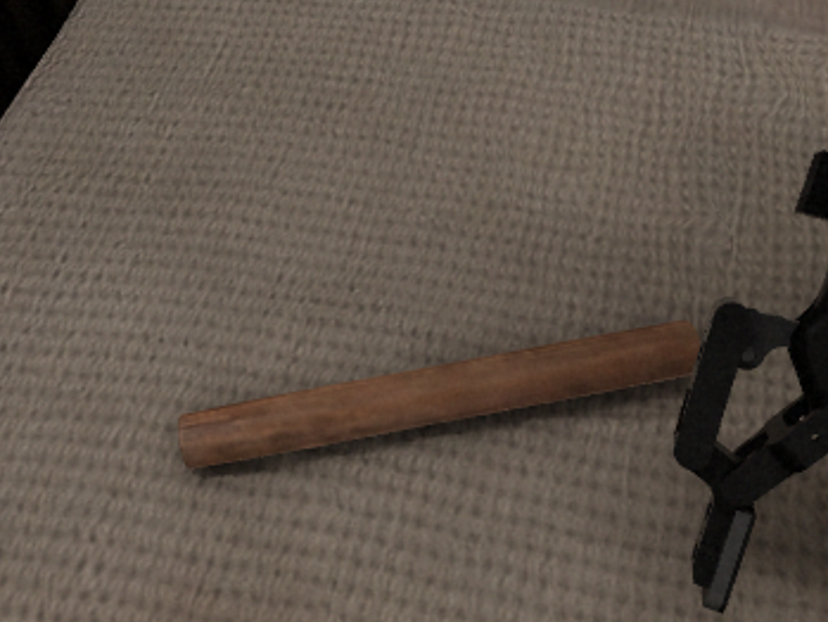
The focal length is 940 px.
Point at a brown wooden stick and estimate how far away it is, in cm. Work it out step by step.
Pixel: (345, 404)
Edges: (434, 366), (445, 422)
Span in pixels = sqrt((445 - 434)^2 + (422 - 366)^2) = 57 px
Real span: about 2.5 cm
Distance from the camera = focal length * real span / span in pixels = 940 * 2.5 / 57 = 41.2 cm
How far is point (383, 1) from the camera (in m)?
0.614
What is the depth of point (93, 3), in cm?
63.2
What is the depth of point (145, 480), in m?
0.432
